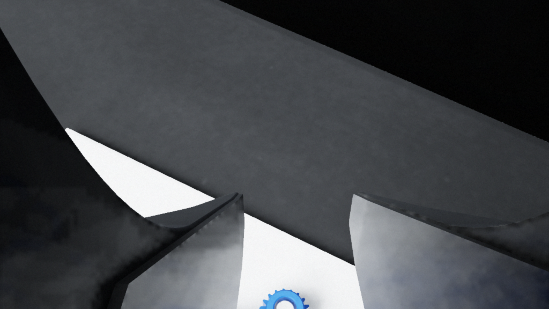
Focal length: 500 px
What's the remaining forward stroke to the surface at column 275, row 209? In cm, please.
8.6 cm
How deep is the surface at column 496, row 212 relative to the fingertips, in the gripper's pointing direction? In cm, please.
8.5 cm
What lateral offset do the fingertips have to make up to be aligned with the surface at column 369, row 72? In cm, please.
right: 5.3 cm
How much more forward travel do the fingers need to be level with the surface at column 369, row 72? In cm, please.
17.7 cm
